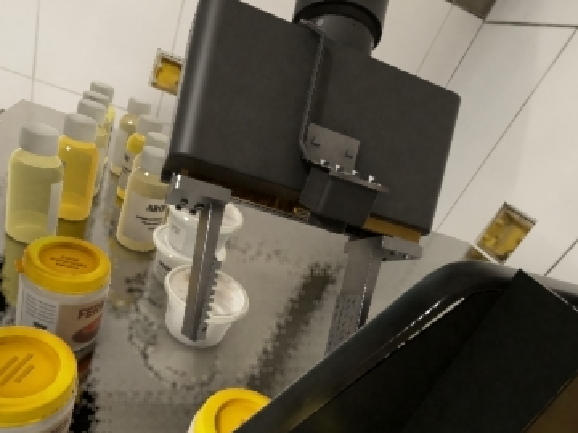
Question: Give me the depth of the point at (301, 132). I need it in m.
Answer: ~0.197 m.

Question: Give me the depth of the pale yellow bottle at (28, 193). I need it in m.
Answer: ~0.319 m.

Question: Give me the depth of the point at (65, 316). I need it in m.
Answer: ~0.235 m.

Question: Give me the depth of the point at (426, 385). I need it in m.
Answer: ~0.148 m.

